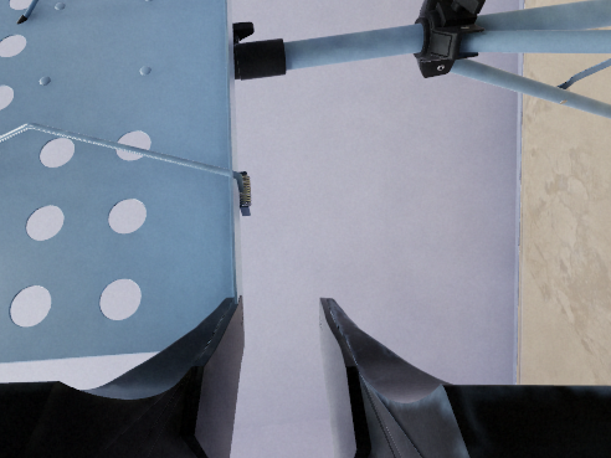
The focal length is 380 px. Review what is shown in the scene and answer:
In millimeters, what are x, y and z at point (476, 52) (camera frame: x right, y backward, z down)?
(112, -263, -118)

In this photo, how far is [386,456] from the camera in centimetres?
6.4

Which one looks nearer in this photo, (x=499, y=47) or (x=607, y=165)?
(x=499, y=47)

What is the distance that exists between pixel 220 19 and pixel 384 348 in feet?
0.76

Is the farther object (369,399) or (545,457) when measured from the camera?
(369,399)

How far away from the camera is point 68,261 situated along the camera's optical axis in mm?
175

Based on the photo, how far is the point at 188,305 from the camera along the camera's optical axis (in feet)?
0.55

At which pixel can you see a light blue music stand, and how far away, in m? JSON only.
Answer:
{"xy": [169, 85], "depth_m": 0.218}

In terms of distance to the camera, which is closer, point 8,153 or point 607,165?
point 8,153

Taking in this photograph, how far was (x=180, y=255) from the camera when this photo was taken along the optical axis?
0.18 meters

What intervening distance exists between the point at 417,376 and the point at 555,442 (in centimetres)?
4.5

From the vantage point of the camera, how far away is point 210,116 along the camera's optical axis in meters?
0.21

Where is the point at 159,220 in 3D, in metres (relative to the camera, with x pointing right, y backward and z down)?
(-0.075, -0.185, -0.004)

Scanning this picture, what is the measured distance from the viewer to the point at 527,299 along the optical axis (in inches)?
27.49

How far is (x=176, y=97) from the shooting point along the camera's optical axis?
0.21 metres

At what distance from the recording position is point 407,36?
269 mm

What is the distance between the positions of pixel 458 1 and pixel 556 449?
284mm

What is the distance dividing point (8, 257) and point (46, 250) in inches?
0.77
